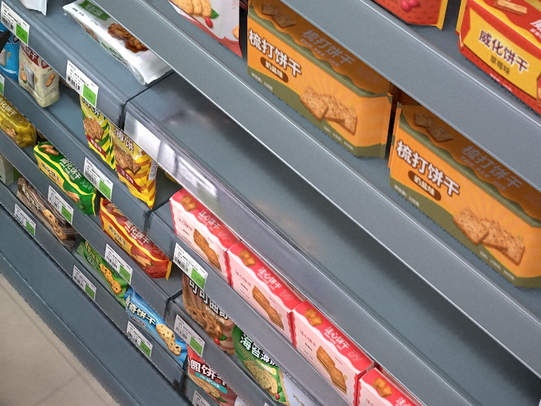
Euclidean distance the pink-red box located at x=259, y=286 to the point at x=372, y=132	1.6 feet.
Euclidean distance the point at x=284, y=139 to the point at x=410, y=198	0.6 feet.
Euclidean distance the point at x=448, y=40 to the point at x=525, y=280	0.9 feet.
